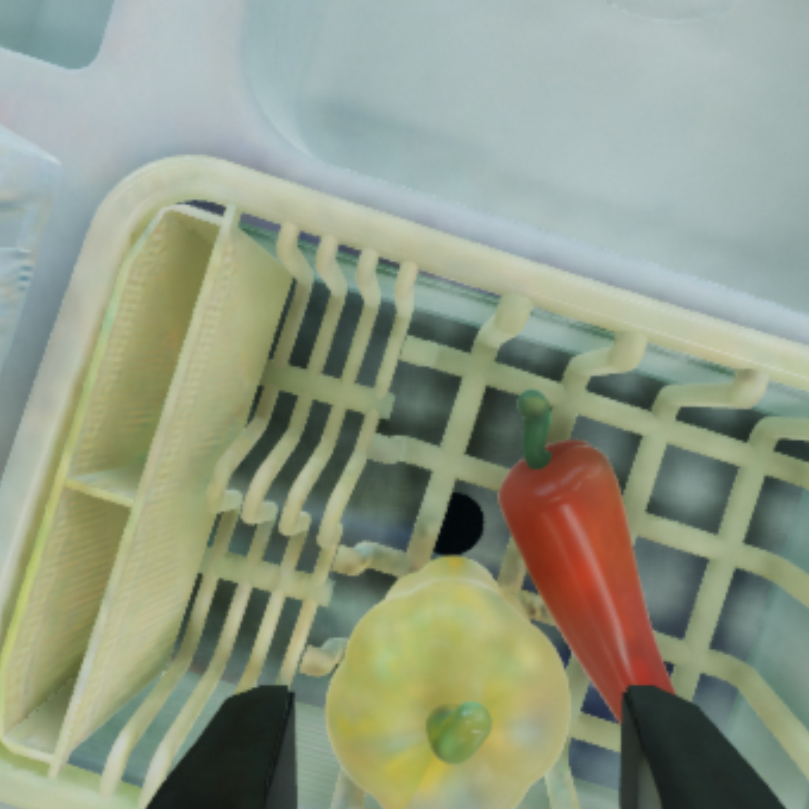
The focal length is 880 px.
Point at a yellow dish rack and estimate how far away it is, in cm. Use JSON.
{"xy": [153, 403], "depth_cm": 19.6}
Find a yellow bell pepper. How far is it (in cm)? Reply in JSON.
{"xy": [443, 636], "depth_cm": 16.5}
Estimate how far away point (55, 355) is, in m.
0.17
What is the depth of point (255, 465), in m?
0.23
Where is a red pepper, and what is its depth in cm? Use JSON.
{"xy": [612, 634], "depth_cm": 20.1}
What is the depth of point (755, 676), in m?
0.21
